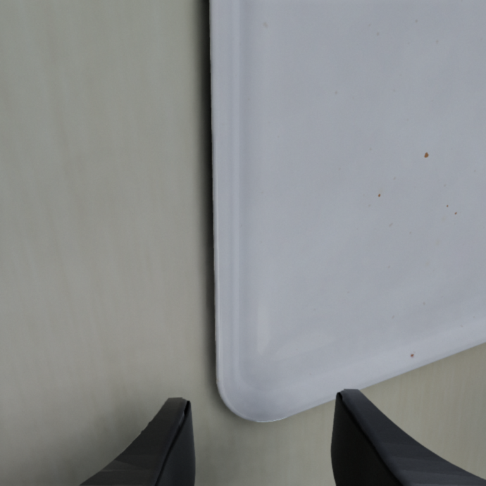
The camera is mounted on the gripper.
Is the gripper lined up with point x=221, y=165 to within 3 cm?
no

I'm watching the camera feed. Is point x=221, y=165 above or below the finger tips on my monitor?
above

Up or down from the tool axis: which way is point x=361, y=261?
up

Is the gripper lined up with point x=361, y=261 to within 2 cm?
no

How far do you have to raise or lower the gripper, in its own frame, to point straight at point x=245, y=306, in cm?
up by 1.7 cm

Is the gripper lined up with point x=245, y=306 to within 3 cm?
yes

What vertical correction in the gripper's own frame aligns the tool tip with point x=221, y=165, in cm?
up by 7.3 cm

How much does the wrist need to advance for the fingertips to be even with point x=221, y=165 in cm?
3.0 cm

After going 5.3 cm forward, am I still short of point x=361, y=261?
yes

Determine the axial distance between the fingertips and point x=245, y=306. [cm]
5.5 cm

